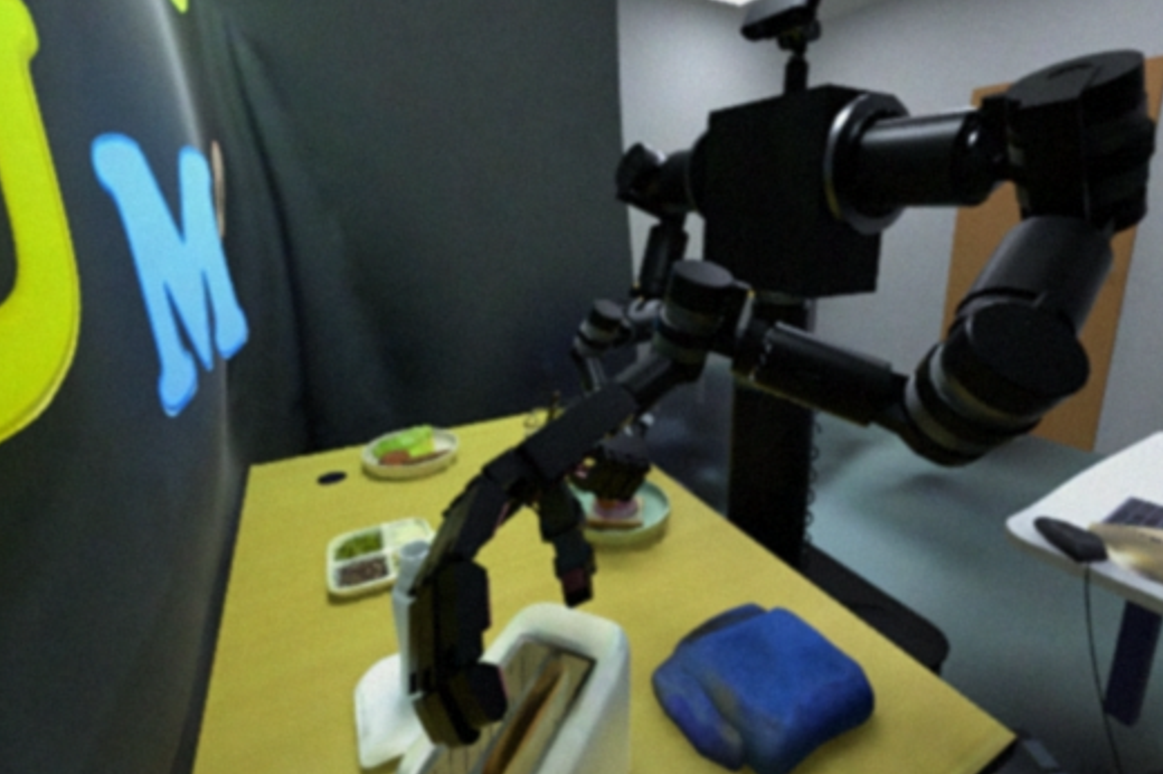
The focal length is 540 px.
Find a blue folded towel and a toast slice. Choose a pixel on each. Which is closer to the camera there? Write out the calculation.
Blue folded towel: pixel (757, 699), depth ≈ 58.3 cm
Toast slice: pixel (524, 750), depth ≈ 41.5 cm
Compare the depths: 41.5 < 58.3
Closer: toast slice
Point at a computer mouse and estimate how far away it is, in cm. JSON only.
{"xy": [1081, 542], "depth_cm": 88.4}
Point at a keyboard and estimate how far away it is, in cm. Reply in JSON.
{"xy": [1152, 513], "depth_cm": 99.9}
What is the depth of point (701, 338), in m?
0.600
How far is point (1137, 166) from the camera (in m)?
0.593
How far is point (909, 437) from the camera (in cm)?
55.7
